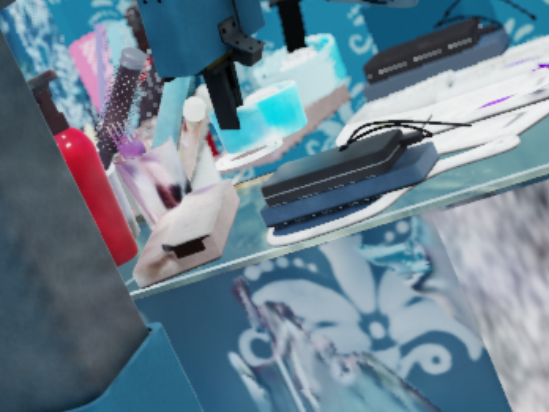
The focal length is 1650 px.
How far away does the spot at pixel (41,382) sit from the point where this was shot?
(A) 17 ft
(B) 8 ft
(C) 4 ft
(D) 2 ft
C
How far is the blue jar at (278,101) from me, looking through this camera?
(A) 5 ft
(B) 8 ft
A
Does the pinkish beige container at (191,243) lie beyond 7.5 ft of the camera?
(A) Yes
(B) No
B
